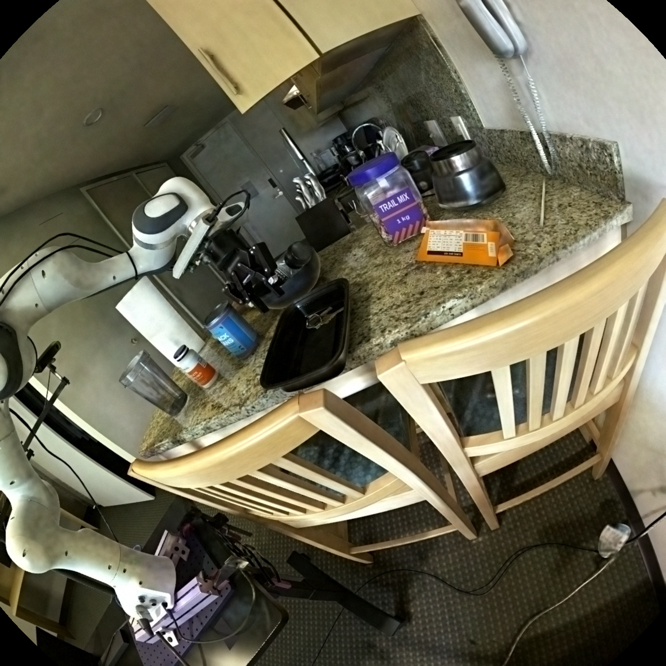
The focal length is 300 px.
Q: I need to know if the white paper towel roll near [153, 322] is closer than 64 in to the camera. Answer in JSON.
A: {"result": true}
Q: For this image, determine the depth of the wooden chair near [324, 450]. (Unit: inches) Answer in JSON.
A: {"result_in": 29.1}
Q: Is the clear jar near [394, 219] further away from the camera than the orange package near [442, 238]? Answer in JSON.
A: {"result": true}
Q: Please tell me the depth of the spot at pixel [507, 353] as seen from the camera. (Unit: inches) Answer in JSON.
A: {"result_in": 9.6}
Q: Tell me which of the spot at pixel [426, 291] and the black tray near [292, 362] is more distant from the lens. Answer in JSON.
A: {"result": "black tray near [292, 362]"}
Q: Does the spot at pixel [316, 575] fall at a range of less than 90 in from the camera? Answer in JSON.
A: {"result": true}
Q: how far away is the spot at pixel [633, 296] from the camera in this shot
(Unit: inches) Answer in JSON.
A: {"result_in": 9.3}
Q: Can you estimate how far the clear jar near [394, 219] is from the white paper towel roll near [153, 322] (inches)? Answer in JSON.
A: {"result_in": 27.3}
